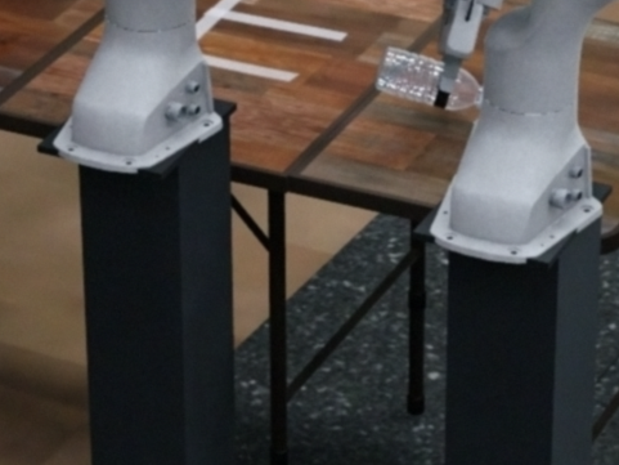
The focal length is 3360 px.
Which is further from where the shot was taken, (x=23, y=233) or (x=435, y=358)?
(x=23, y=233)

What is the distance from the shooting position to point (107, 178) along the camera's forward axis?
416.3cm

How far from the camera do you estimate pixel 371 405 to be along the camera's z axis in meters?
5.132

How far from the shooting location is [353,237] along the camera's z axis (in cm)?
557.8

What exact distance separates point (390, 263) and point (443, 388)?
389mm

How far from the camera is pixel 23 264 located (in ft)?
18.142

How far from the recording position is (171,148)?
4.078 m

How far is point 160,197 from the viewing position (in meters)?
4.141

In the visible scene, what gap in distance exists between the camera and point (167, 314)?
13.848 feet

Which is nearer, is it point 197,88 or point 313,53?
point 197,88

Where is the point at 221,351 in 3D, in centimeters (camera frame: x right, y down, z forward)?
(-11.3, 15.3, 434.9)

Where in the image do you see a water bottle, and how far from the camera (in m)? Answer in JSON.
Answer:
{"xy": [406, 76], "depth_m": 4.394}

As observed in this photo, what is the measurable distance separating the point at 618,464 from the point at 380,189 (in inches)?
34.26

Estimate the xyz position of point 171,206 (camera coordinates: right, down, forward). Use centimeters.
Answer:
(-16.9, -3.2, 413.9)

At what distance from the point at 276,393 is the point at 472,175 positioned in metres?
0.796

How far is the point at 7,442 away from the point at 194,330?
89.0 cm

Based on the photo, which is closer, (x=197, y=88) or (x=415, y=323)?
(x=197, y=88)

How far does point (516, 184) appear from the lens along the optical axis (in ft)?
12.660
